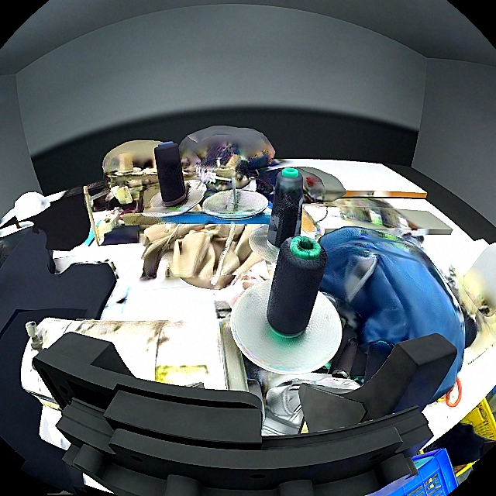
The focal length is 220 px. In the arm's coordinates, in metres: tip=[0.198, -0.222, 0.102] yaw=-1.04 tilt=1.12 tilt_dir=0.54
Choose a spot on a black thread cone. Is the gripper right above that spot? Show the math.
Black thread cone: at (304, 260)
Going straight down, the gripper lands at: (251, 417)
Offset right in the image ≈ 0.039 m
Offset up in the image ≈ 0.078 m
Image right, in the arm's axes = (cos(yaw), sin(yaw)) = (cos(-1.04), sin(-1.04)) = (0.506, -0.862)
Image up, in the arm's axes = (-sin(yaw), cos(yaw)) = (0.862, 0.506)
Move = offset right × image right + offset up × image up = 0.039 × (0.506, -0.862) + 0.078 × (0.862, 0.506) = (0.087, 0.006) m
New position = tip + move = (0.198, -0.222) + (0.087, 0.006) = (0.285, -0.216) m
Distance to move = √(0.087² + 0.006²) = 0.087 m
Lined up (within 0.02 m)? 0.087 ≥ 0.02, so no
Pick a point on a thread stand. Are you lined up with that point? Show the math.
Thread stand: at (306, 345)
Going straight down, the gripper lands at: (251, 417)
Offset right in the image ≈ 0.055 m
Offset up in the image ≈ 0.057 m
Image right, in the arm's axes = (cos(yaw), sin(yaw)) = (cos(-1.04), sin(-1.04)) = (0.506, -0.862)
Image up, in the arm's axes = (-sin(yaw), cos(yaw)) = (0.862, 0.506)
Move = offset right × image right + offset up × image up = 0.055 × (0.506, -0.862) + 0.057 × (0.862, 0.506) = (0.077, -0.019) m
New position = tip + move = (0.198, -0.222) + (0.077, -0.019) = (0.275, -0.241) m
Distance to move = √(0.077² + (-0.019)²) = 0.079 m
Lined up (within 0.02 m)? 0.079 ≥ 0.02, so no
